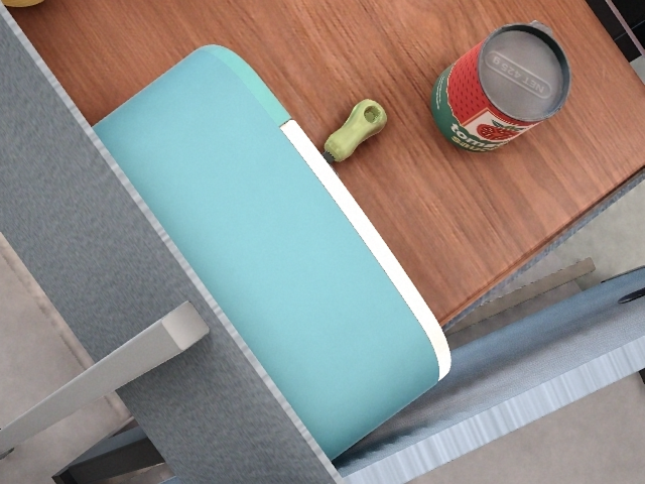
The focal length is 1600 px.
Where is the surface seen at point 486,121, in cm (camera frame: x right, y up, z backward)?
(10.5, 7.7, -102.4)

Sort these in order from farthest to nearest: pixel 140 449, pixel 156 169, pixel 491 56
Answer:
pixel 140 449 → pixel 491 56 → pixel 156 169

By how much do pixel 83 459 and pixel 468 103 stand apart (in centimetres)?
66.9

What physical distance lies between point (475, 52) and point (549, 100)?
0.187 ft

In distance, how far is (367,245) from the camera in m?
0.881

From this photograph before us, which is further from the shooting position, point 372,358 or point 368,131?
point 368,131

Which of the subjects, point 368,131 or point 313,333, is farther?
point 368,131

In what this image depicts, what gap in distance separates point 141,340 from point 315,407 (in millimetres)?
100

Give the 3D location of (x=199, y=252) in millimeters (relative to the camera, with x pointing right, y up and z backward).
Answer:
(-66, -6, -850)

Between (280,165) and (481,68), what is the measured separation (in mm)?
197

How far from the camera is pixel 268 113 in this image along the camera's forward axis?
878mm

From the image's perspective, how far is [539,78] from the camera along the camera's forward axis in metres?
1.023

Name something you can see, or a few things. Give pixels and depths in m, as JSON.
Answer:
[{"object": "red tomato sauce can", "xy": [499, 107], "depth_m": 1.002}]

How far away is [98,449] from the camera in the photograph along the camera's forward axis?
4.984 feet

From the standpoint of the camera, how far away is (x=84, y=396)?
1065 millimetres

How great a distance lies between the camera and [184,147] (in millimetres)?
859

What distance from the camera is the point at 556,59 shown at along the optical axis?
1029mm

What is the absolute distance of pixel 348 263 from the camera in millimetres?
875
